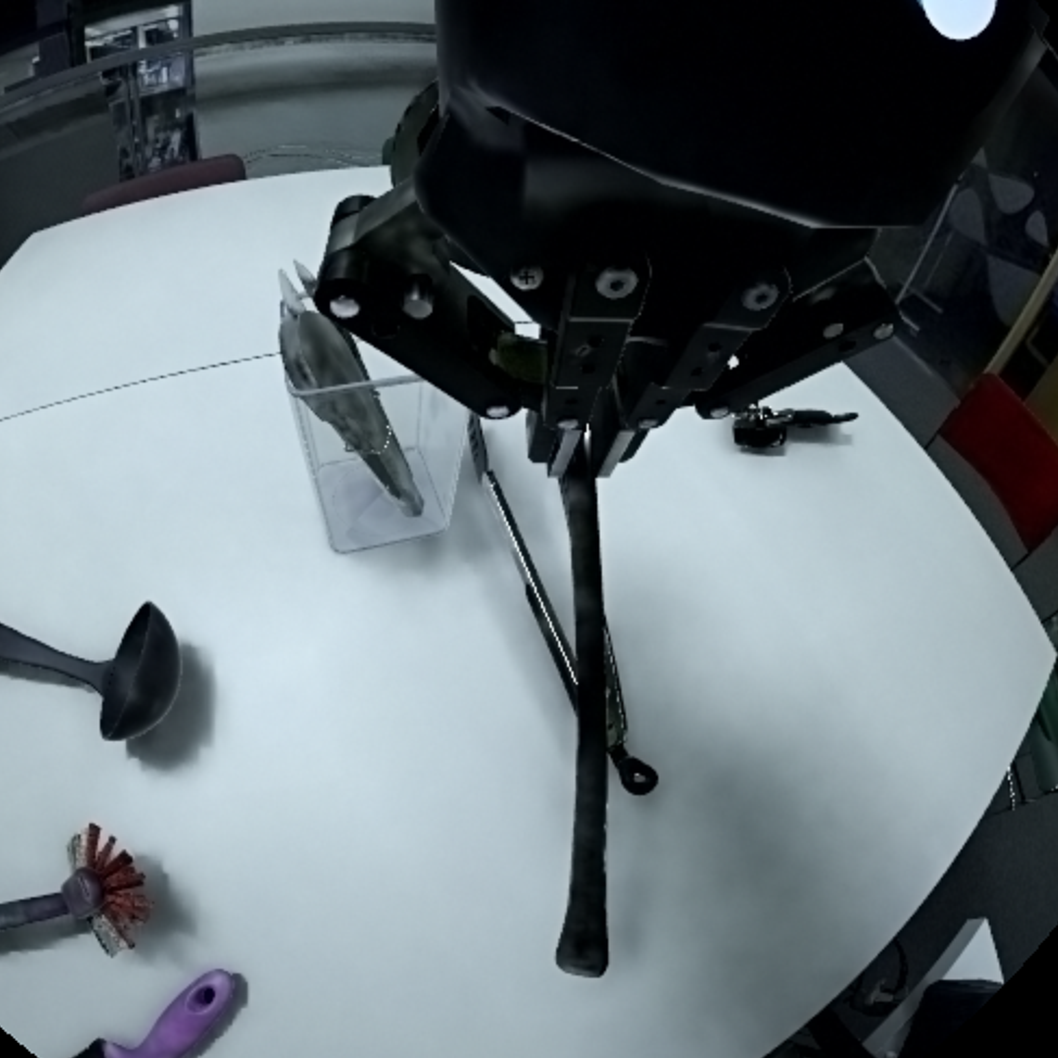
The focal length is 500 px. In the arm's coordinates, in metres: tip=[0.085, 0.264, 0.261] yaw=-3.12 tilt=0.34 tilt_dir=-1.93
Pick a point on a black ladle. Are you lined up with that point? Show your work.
Black ladle: at (142, 672)
Where the gripper would land: (492, 659)
Error right in the image ≈ -0.205 m
Error up in the image ≈ -0.054 m
Image right, in the arm's axes = (cos(yaw), sin(yaw)) = (cos(-3.12), sin(-3.12)) = (-1.000, -0.022)
Image up, in the arm's axes = (-sin(yaw), cos(yaw)) = (0.022, -1.000)
Move = error right * image right + error up * image up = -0.205 * (-1.000, -0.022) + (-0.054) * (0.022, -1.000) = (0.204, 0.059) m
Goal = tip + move = (0.085, 0.264) + (0.204, 0.059) = (0.289, 0.323) m
Distance to move = sqrt(0.204^2 + 0.059^2) = 0.212 m
Lined up (within 0.02 m)? 0.212 >= 0.02, so no
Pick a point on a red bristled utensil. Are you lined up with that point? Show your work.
Red bristled utensil: at (109, 902)
Where the gripper would land: (492, 659)
Error right in the image ≈ -0.213 m
Error up in the image ≈ -0.191 m
Image right, in the arm's axes = (cos(yaw), sin(yaw)) = (cos(-3.12), sin(-3.12)) = (-1.000, -0.022)
Image up, in the arm's axes = (-sin(yaw), cos(yaw)) = (0.022, -1.000)
Move = error right * image right + error up * image up = -0.213 * (-1.000, -0.022) + (-0.191) * (0.022, -1.000) = (0.209, 0.196) m
Goal = tip + move = (0.085, 0.264) + (0.209, 0.196) = (0.294, 0.460) m
Distance to move = sqrt(0.209^2 + 0.196^2) = 0.287 m
Lined up (within 0.02 m)? 0.287 >= 0.02, so no
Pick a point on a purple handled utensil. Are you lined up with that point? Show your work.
Purple handled utensil: at (218, 978)
Where the gripper would land: (492, 659)
Error right in the image ≈ -0.159 m
Error up in the image ≈ -0.228 m
Image right, in the arm's axes = (cos(yaw), sin(yaw)) = (cos(-3.12), sin(-3.12)) = (-1.000, -0.022)
Image up, in the arm's axes = (-sin(yaw), cos(yaw)) = (0.022, -1.000)
Move = error right * image right + error up * image up = -0.159 * (-1.000, -0.022) + (-0.228) * (0.022, -1.000) = (0.154, 0.231) m
Goal = tip + move = (0.085, 0.264) + (0.154, 0.231) = (0.239, 0.495) m
Distance to move = sqrt(0.154^2 + 0.231^2) = 0.278 m
Lined up (within 0.02 m)? 0.278 >= 0.02, so no
